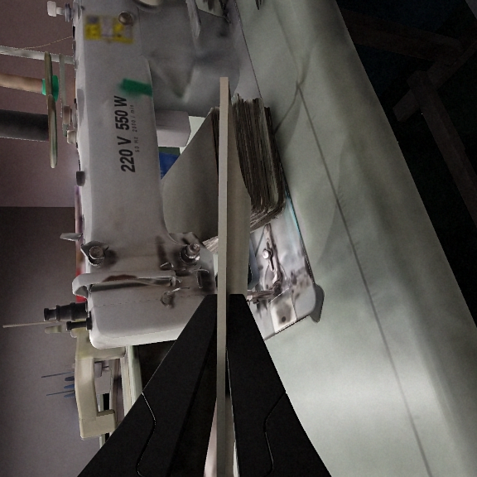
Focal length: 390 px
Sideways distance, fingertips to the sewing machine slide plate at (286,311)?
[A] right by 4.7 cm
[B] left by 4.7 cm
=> A
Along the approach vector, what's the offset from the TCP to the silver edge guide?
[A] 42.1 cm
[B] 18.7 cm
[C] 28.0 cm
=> C
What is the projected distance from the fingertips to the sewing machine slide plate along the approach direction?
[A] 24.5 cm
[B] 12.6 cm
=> A
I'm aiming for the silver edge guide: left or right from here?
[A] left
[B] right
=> B
